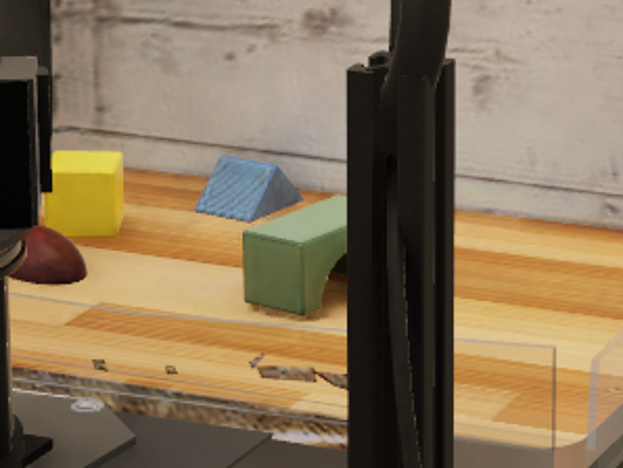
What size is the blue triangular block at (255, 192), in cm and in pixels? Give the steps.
True size ≈ 4.0 cm
Opposite edges: (207, 183), (300, 201)
Size in the image = √((300 - 207)² + (201 - 183)²) = 95 px
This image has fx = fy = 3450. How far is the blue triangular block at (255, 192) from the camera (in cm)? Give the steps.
Depth = focal length · true size / size in the image = 3450 · 4.0 / 95 = 145.3 cm
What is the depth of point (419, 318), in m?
0.810
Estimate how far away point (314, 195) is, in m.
1.467
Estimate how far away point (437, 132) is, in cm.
81.1
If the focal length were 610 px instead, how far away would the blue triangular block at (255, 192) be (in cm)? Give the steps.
Depth = focal length · true size / size in the image = 610 · 4.0 / 95 = 25.7 cm
